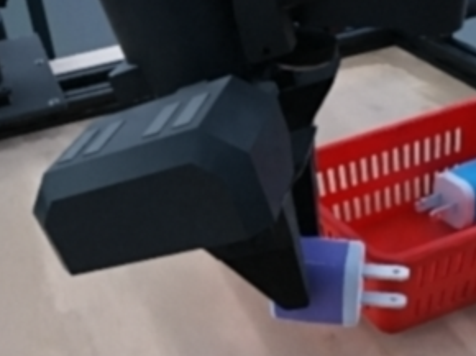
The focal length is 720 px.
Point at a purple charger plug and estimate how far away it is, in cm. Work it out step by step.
Position in the image: (335, 269)
Edges: (335, 324), (345, 239)
Size in the image = √((345 − 335)² + (324 − 239)²) = 86 px
Physical size ≈ 3.2 cm
Depth = focal length × physical size ÷ size in the image = 720 × 3.2 ÷ 86 = 26.8 cm
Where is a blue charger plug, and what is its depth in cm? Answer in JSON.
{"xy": [468, 197], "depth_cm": 38.0}
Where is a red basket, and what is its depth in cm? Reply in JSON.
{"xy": [440, 260], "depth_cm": 31.4}
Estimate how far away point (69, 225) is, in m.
0.181
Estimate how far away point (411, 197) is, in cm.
41.5
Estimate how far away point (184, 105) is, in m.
0.180
